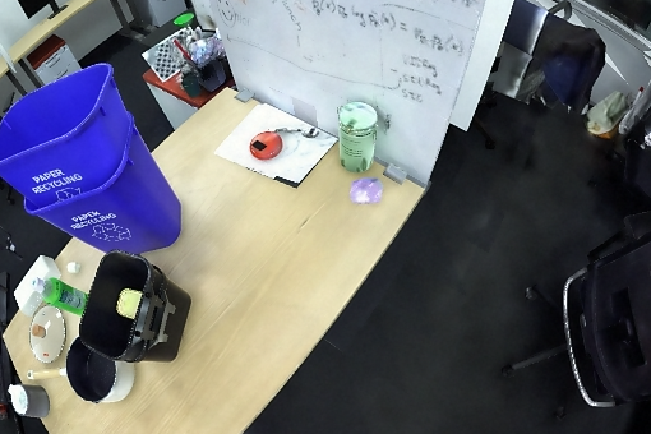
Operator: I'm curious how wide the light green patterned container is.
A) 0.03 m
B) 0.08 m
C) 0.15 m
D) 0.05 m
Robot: B)
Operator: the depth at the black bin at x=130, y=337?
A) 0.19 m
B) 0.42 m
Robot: B)
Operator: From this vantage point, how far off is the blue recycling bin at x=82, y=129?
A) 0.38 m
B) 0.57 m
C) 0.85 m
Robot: A)
